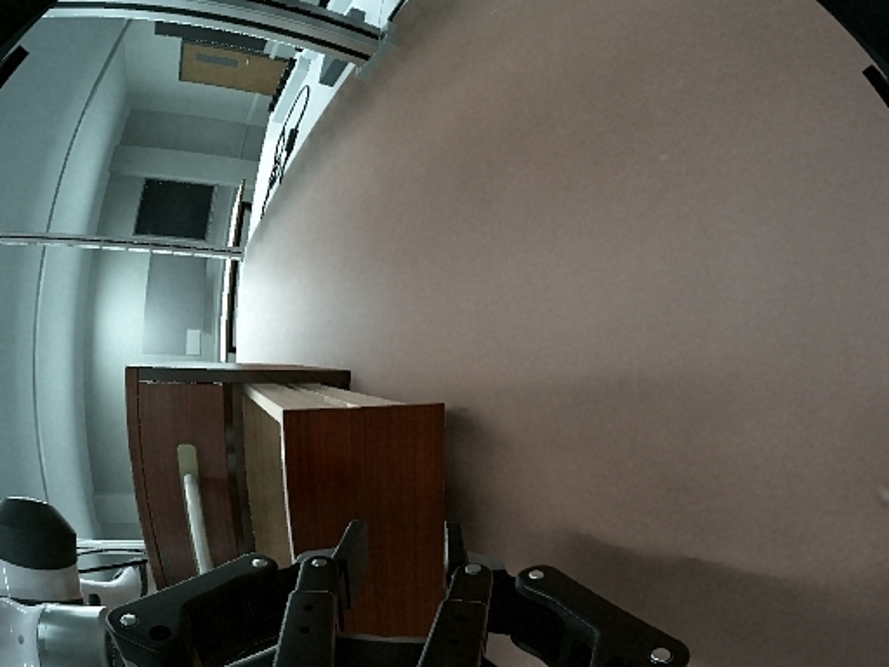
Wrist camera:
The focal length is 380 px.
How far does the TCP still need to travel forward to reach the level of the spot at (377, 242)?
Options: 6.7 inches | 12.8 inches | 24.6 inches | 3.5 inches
6.7 inches
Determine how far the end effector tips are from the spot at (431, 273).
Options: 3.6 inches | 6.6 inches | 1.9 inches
6.6 inches
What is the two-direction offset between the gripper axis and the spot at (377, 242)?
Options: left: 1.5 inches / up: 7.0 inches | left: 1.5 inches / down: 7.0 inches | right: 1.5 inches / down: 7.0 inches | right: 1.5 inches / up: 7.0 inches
left: 1.5 inches / up: 7.0 inches
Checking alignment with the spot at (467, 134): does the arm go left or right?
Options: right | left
right
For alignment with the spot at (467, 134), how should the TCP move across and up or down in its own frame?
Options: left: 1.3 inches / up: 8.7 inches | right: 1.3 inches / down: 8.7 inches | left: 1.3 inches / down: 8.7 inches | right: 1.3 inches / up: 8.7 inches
right: 1.3 inches / up: 8.7 inches
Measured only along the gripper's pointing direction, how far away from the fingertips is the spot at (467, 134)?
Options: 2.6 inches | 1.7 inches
2.6 inches
